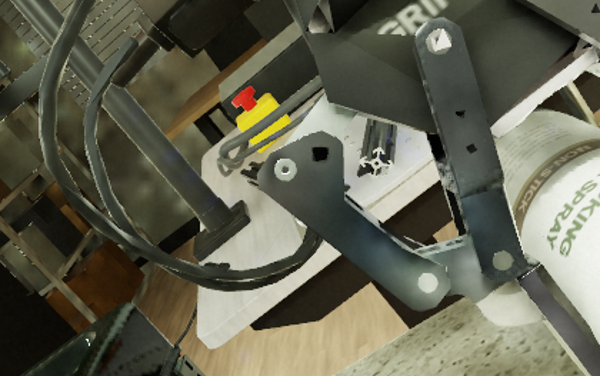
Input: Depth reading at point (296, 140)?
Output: 19.6 cm
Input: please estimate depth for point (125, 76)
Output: 28.6 cm
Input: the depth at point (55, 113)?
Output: 22.7 cm
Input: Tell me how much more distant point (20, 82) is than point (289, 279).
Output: 15.8 cm
